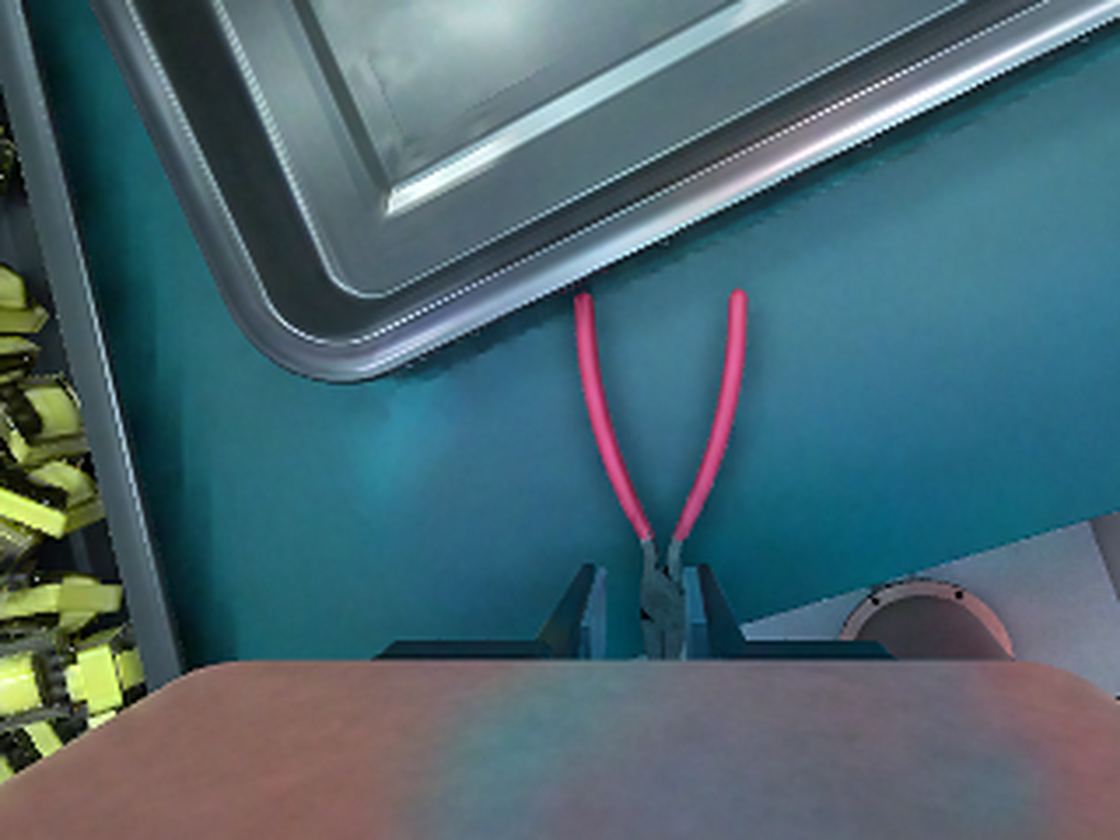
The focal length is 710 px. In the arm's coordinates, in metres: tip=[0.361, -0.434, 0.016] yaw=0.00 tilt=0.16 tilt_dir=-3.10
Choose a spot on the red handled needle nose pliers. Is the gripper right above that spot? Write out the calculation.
Red handled needle nose pliers: at (656, 593)
Where the gripper would land: (655, 587)
Error right in the picture ≈ 0.000 m
Error up in the picture ≈ -0.001 m
Picture right, in the arm's axes = (cos(yaw), sin(yaw)) = (cos(0.00), sin(0.00)) = (1.000, 0.000)
Picture up, in the arm's axes = (-sin(yaw), cos(yaw)) = (0.000, 1.000)
Move = error right × picture right + error up × picture up = 0.000 × (1.000, 0.000) + (-0.001) × (0.000, 1.000) = (0.000, -0.001) m
Target = tip + move = (0.361, -0.434) + (0.000, -0.001) = (0.361, -0.435) m
Distance to move = √(0.000² + (-0.001)²) = 0.001 m
Lined up (within 0.02 m)? 0.001 < 0.02, so yes
